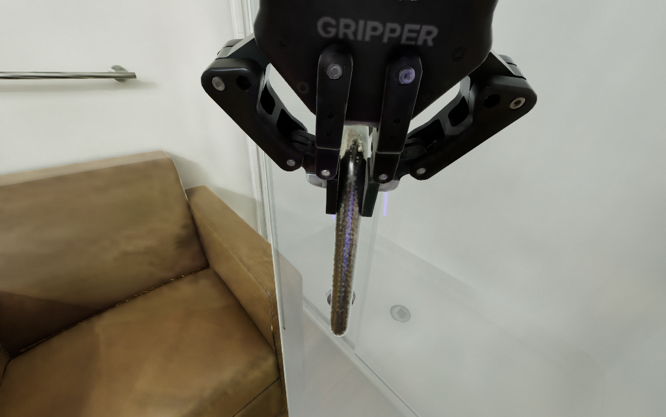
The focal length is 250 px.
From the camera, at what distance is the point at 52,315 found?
749mm

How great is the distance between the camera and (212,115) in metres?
1.059

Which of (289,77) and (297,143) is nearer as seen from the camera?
(289,77)

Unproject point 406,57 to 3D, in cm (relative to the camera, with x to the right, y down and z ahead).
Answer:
(2.4, -5.0, 8.4)

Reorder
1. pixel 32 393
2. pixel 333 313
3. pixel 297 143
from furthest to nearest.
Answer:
pixel 32 393, pixel 333 313, pixel 297 143

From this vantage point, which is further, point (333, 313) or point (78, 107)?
point (78, 107)

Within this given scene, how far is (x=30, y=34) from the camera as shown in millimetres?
672

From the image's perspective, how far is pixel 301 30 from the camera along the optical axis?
0.085 m

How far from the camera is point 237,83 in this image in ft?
0.327

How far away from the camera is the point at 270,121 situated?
118 mm

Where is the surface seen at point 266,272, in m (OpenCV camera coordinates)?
(-0.172, 0.167, 0.659)

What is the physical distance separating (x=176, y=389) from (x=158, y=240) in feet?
1.575

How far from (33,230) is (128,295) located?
1.044 ft

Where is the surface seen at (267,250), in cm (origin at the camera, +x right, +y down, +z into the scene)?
(-18.9, 12.1, 72.9)

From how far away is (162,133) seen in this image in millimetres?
964

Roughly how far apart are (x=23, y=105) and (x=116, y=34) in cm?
32.8

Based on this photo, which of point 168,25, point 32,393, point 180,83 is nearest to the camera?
point 32,393

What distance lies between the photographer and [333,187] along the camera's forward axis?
151 millimetres

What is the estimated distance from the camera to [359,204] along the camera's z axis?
0.168m

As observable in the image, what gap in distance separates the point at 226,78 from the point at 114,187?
96.0cm

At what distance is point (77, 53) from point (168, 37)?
0.259 meters

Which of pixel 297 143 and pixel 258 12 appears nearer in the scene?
pixel 258 12
